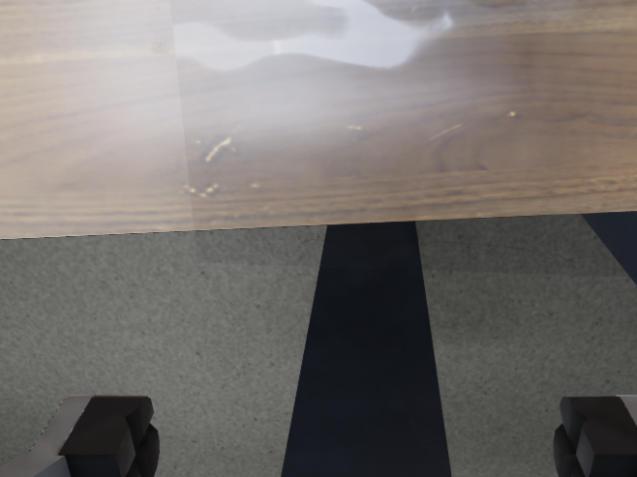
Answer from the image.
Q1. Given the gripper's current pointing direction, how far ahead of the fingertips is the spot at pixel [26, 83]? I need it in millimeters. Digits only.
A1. 269

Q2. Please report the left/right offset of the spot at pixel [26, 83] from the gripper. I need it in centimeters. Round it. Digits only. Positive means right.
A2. -19

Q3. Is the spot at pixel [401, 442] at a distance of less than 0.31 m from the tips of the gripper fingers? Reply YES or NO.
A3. NO

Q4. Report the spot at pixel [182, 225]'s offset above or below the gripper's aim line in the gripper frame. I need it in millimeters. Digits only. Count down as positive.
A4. 78

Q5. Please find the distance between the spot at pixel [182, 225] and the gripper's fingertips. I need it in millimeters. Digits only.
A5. 299

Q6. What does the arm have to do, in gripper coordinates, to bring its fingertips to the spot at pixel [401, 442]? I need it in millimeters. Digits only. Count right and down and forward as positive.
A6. [35, 305, 311]

